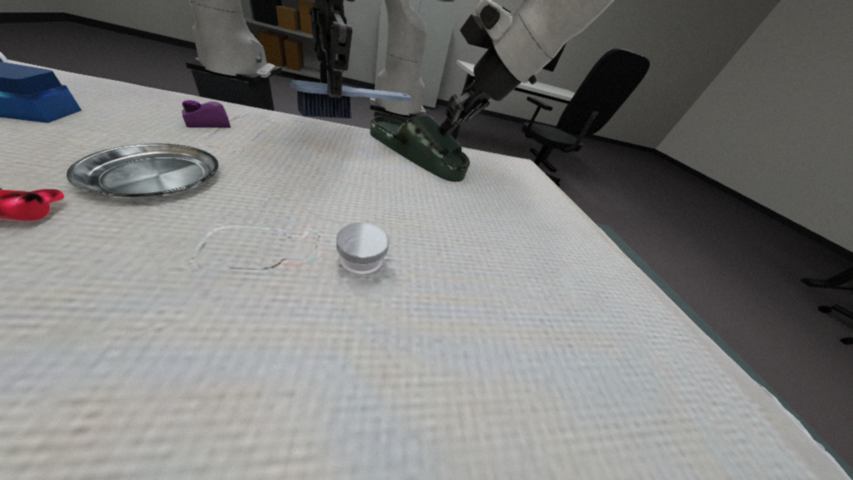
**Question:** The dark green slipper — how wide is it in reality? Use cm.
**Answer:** 10.0 centimeters

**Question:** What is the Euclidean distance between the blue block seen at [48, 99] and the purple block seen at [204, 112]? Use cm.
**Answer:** 18.3 centimeters

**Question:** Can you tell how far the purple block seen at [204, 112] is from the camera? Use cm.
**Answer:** 45.3 centimeters

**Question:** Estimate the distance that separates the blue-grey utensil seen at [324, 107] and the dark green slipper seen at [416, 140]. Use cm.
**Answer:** 18.1 centimeters

